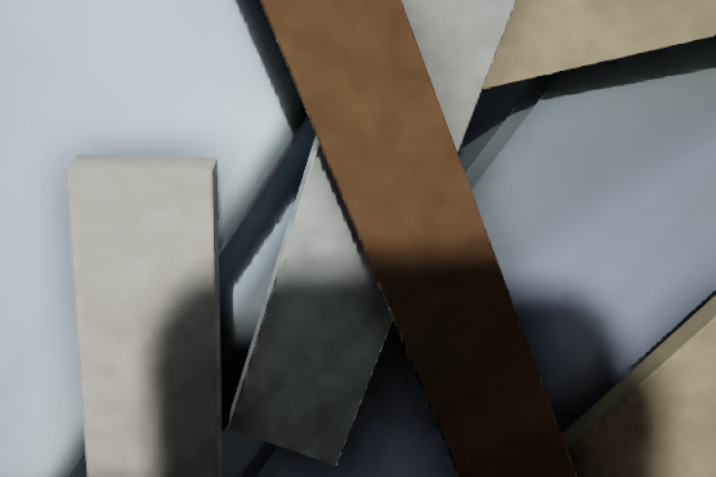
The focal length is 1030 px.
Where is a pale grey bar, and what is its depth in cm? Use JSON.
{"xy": [143, 391], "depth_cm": 8.9}
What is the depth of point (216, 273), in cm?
8.7
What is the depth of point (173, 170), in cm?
8.1
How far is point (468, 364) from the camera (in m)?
0.08
